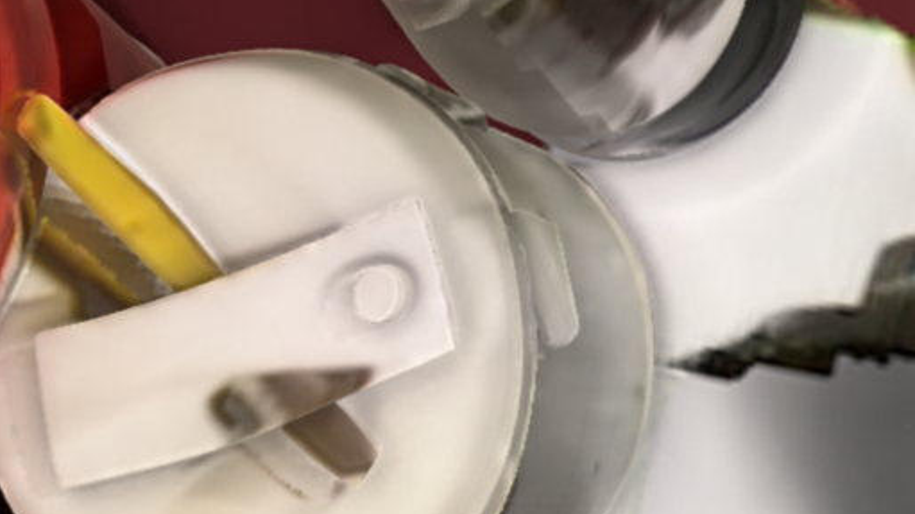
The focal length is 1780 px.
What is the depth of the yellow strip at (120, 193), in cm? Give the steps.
True span ≈ 2.0 cm
Opposite edges: (98, 216), (137, 177)
Apparent span = sqrt((137 - 98)^2 + (216 - 177)^2) = 55 px
Depth = focal length * true span / apparent span = 1780 * 2.0 / 55 = 64.7 cm
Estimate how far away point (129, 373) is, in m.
0.62
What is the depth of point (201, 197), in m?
0.64
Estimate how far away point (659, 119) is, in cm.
74.9
